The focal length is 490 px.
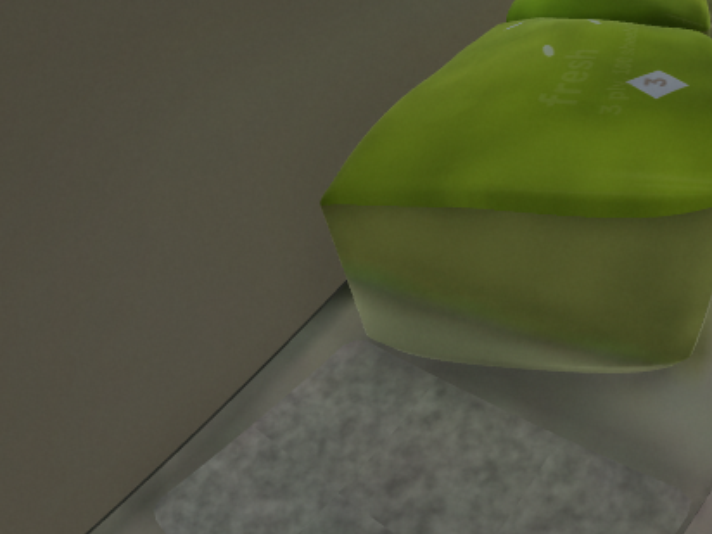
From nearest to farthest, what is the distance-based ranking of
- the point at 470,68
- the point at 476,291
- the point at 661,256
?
1. the point at 661,256
2. the point at 476,291
3. the point at 470,68

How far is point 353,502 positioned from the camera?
0.350 feet

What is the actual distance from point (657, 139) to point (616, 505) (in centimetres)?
7.5

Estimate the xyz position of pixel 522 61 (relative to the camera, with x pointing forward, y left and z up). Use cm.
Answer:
(12.0, -4.6, 5.4)

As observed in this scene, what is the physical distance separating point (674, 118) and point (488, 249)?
4.9 centimetres

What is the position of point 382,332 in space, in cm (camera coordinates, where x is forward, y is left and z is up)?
(13.0, -0.7, -1.7)

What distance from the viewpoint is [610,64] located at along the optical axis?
10.8 centimetres

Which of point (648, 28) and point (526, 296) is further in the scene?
point (648, 28)

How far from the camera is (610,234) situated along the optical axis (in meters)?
0.084

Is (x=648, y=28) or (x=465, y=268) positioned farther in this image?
(x=648, y=28)

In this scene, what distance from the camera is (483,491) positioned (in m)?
0.101

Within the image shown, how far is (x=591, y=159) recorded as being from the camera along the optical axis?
84 mm

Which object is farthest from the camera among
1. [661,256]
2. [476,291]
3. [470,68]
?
[470,68]

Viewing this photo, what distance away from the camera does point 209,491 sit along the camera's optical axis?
0.116 meters

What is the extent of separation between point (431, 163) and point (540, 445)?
69 mm

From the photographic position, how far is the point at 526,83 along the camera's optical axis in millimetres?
108

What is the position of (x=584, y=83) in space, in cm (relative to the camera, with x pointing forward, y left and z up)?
(10.2, -5.5, 4.2)

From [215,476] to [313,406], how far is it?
0.108ft

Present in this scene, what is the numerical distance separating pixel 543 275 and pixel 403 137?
43 millimetres

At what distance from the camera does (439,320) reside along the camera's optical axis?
117 mm

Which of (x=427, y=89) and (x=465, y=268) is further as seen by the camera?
(x=427, y=89)

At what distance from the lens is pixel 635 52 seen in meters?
0.112

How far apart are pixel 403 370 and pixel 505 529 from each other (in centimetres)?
5.3
